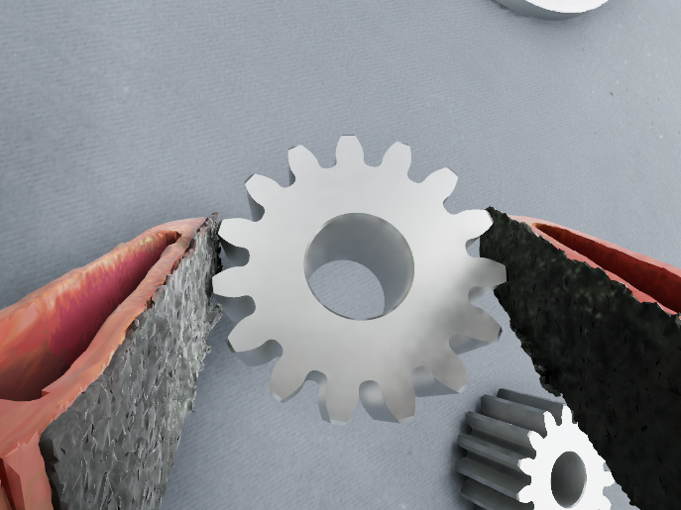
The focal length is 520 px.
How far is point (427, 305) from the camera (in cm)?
7.1
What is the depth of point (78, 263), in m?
0.12
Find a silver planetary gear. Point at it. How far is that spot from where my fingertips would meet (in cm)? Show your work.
Where the fingertips would meet: at (347, 267), depth ≈ 8.8 cm
Silver planetary gear: at (301, 334), depth ≈ 7.0 cm
Forward = object depth − fingertip depth = 7.0 − 8.8 = -1.8 cm
Right of the fingertips ≈ -0.8 cm
Down from the fingertips ≈ 0.7 cm
Straight-line distance = √(forward² + right² + down²) = √((-1.8)² + (-0.8)² + 0.7²) = 2.1 cm
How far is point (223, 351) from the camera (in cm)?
13.8
